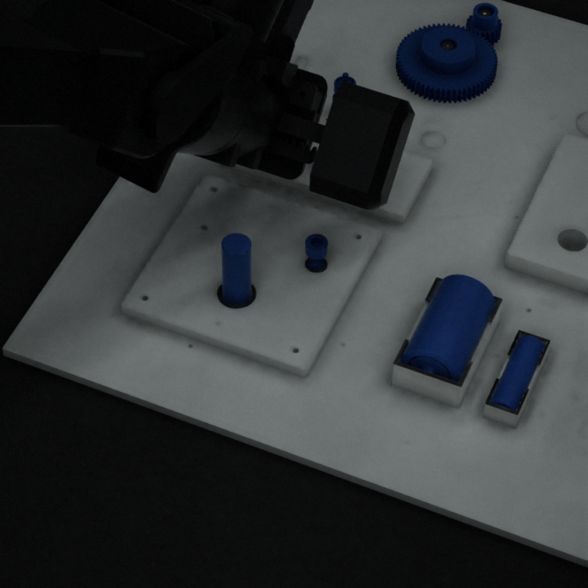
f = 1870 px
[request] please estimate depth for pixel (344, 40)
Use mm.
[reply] It's about 1180 millimetres away.
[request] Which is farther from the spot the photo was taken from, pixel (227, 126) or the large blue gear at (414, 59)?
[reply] It would be the large blue gear at (414, 59).
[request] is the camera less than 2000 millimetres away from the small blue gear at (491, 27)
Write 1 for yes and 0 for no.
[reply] 1
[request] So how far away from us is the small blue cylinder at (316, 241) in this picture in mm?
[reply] I'd say 1038 millimetres.
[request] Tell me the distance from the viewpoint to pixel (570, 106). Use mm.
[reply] Its depth is about 1145 millimetres.
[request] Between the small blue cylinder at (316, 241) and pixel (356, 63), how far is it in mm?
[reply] Straight line: 175 millimetres.
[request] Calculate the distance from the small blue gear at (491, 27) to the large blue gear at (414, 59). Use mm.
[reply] 57 millimetres
